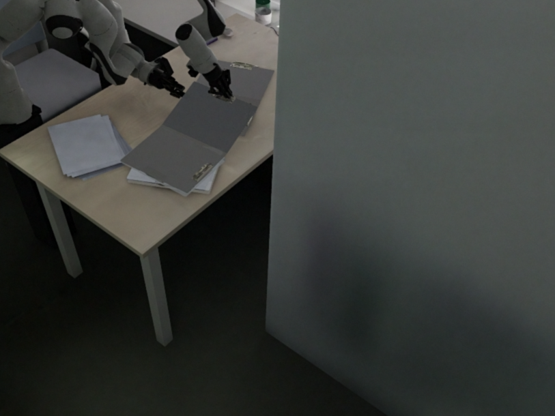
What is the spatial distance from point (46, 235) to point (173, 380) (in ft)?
3.211

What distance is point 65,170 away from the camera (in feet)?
7.474

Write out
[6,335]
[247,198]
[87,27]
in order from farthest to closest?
[247,198], [6,335], [87,27]

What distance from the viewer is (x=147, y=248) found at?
205.9 centimetres

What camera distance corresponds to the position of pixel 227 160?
7.779ft

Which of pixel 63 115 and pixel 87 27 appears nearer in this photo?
pixel 87 27

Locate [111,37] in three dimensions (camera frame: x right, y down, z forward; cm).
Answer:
(-62.0, -63.7, 228.1)

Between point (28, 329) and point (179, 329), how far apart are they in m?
0.651

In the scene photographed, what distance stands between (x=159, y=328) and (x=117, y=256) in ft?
1.888

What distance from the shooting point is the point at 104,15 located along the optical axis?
7.179ft

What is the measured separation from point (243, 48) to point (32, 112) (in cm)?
100.4

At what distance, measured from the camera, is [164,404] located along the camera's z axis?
8.055 ft

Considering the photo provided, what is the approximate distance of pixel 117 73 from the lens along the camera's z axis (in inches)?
96.11

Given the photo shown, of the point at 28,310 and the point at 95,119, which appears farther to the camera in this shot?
the point at 28,310

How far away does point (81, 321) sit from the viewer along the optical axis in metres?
2.707

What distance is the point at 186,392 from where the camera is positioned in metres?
2.493

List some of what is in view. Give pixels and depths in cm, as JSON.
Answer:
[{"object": "grey open folder", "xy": [185, 161], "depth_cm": 229.5}]

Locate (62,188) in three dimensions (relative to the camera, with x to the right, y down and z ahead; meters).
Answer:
(-0.785, -0.071, 2.236)
